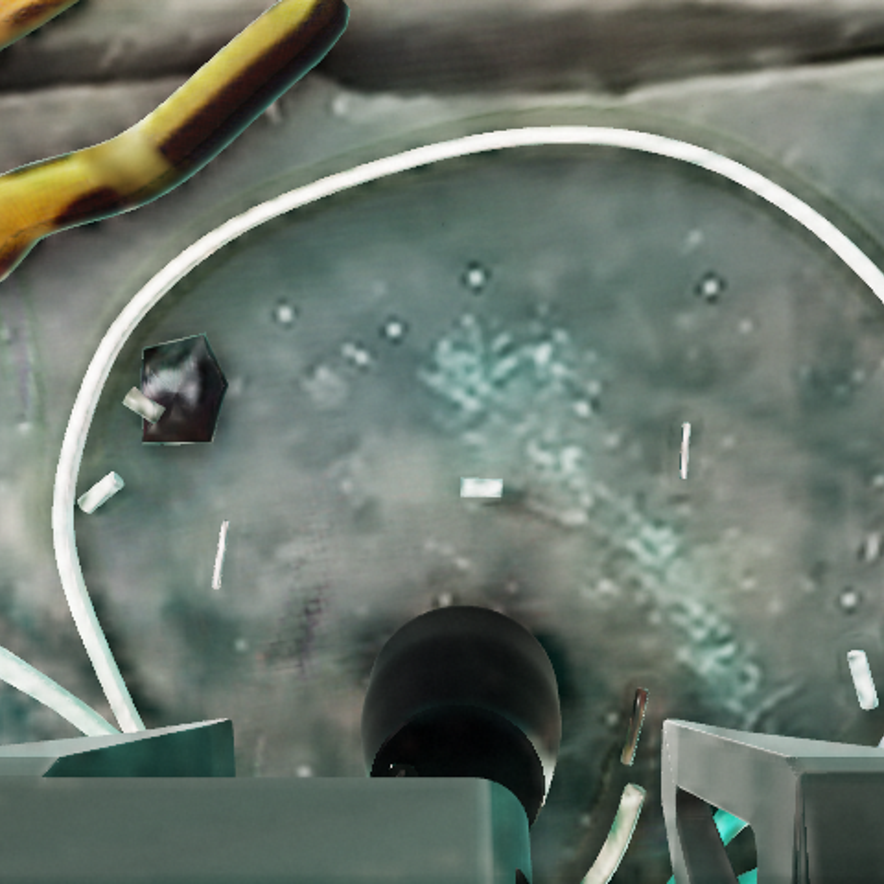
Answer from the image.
Input: Distance from the jaw tips to the wire offcut at <623, 825> along the approach axis (cm)? Reply in plain English.
Output: The forward offset of the wire offcut at <623, 825> from the gripper's fingertips along the gripper's axis is 3.9 centimetres.
Input: Is the wire offcut at <623, 825> located at the right of the gripper, in this picture? Yes or no?
Output: yes
Input: how far is pixel <8, 632> away from the gripper tips
Use cm. Reply in plain English.
Output: Right now, pixel <8, 632> is 10.8 centimetres from the gripper tips.
Input: My fingers vs pixel <282, 398>: how far apart, left to right (cm)? Reply in plain English.
Output: The off-center distance of pixel <282, 398> from the gripper centerline is 3.5 centimetres left.
